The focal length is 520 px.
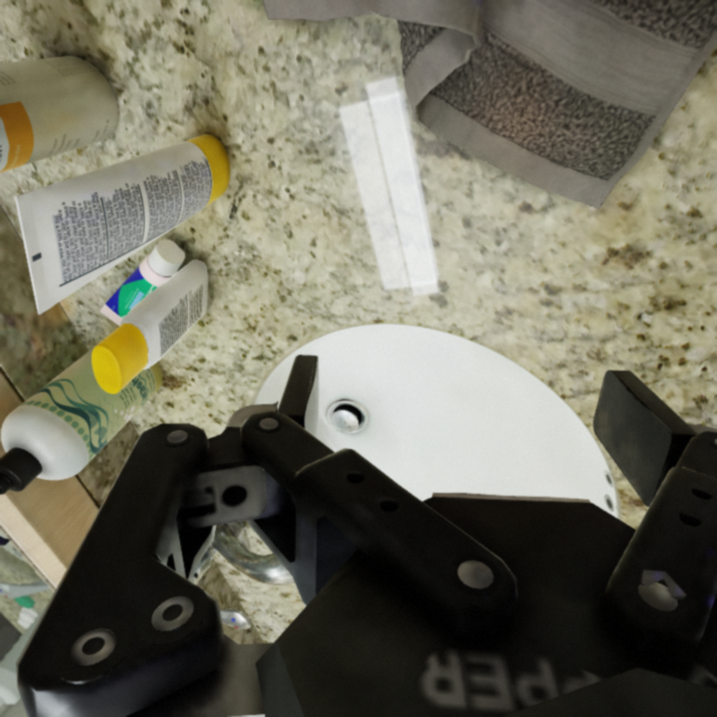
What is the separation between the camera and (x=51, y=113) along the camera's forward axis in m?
0.300

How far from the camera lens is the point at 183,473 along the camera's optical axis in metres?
0.099

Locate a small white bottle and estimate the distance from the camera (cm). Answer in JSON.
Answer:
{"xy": [158, 313], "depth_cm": 34.8}

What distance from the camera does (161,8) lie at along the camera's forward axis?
0.309 metres

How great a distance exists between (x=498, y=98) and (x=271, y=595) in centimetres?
60.7

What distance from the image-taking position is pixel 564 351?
36.3cm

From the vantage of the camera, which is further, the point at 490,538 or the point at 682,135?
the point at 682,135

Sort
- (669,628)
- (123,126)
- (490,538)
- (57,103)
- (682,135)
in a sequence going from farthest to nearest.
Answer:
1. (123,126)
2. (57,103)
3. (682,135)
4. (490,538)
5. (669,628)

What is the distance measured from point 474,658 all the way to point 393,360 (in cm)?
51.4

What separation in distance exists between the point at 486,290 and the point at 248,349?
204 mm

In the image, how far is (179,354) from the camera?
1.520 ft

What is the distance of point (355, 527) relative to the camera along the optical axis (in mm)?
82

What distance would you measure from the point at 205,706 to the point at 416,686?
27 millimetres

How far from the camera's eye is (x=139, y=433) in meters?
0.543

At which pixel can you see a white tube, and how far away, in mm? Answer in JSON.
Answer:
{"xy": [60, 246], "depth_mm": 241}

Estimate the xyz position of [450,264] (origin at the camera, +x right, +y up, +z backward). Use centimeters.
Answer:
(6.2, 6.3, -35.0)

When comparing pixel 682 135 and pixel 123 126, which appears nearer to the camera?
pixel 682 135

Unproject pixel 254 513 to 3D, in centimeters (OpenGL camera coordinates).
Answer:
(-2.3, -3.4, -11.4)

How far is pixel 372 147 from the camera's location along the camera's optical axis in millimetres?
321
